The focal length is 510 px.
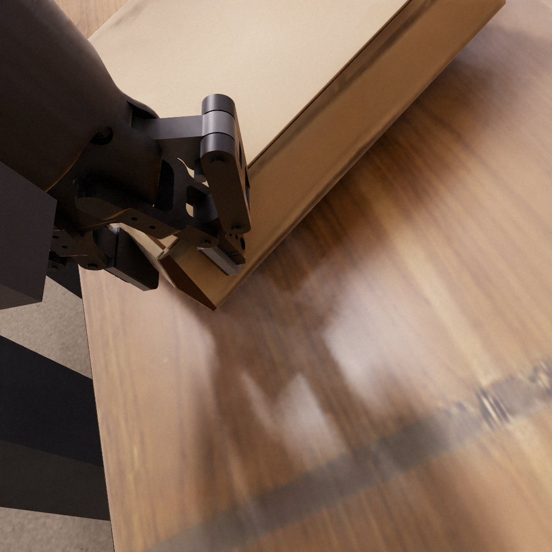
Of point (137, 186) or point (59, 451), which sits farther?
point (59, 451)

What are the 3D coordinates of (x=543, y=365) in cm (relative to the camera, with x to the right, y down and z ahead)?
(13.0, 4.4, 24.8)

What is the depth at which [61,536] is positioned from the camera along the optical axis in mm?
1247

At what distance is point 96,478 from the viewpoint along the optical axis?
2.380ft

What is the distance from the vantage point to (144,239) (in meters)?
0.26

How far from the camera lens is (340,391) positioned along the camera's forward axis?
276 mm

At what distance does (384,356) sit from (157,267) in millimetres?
131

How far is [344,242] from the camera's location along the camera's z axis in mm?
321

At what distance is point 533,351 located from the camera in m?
0.25

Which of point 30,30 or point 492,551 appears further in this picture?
point 492,551

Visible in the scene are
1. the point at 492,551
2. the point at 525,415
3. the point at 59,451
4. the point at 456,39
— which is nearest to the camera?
the point at 492,551

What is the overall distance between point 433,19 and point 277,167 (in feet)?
0.42

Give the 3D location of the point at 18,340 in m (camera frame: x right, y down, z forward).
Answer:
(-0.818, 0.204, 1.619)

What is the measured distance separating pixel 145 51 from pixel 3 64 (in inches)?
9.40

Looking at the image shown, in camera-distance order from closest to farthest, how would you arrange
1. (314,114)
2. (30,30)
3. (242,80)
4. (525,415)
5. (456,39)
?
(30,30)
(525,415)
(314,114)
(242,80)
(456,39)

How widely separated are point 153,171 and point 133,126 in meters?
0.02

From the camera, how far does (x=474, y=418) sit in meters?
0.25

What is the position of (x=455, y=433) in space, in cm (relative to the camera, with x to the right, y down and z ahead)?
(8.7, 7.6, 24.7)

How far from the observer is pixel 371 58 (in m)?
0.28

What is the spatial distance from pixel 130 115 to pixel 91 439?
0.64 metres

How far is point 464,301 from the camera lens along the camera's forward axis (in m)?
0.28

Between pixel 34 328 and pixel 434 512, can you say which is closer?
pixel 434 512

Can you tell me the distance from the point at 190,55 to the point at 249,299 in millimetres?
158
